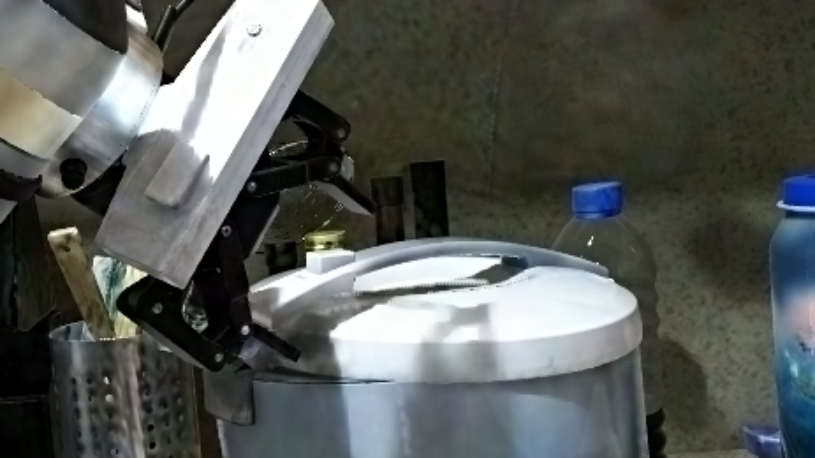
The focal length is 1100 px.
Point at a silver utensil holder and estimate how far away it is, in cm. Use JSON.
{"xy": [102, 358], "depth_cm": 90.3}
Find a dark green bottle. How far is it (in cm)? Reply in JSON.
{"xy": [423, 196], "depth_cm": 91.1}
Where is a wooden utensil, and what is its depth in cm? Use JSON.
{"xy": [87, 302], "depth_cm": 88.8}
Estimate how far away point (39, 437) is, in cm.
96.8
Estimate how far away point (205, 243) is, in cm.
44.9
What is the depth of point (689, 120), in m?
1.037
